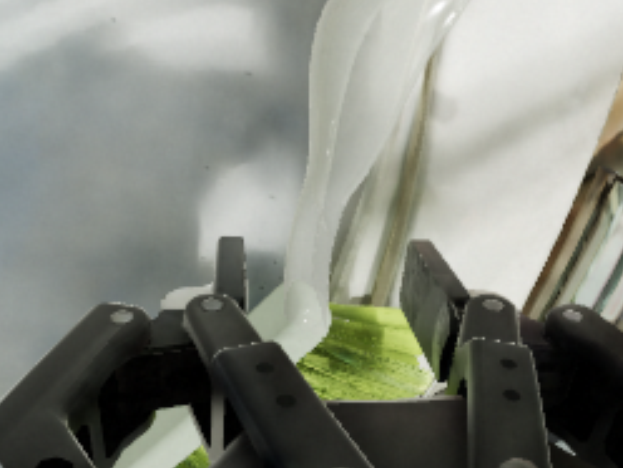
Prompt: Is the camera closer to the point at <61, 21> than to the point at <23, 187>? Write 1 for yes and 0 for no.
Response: 1

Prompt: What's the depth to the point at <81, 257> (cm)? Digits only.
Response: 20.6

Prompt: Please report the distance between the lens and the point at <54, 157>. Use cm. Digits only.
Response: 18.7

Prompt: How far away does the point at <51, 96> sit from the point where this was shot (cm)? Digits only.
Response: 17.7

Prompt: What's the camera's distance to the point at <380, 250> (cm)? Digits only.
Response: 23.9

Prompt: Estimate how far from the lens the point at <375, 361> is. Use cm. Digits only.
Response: 20.4

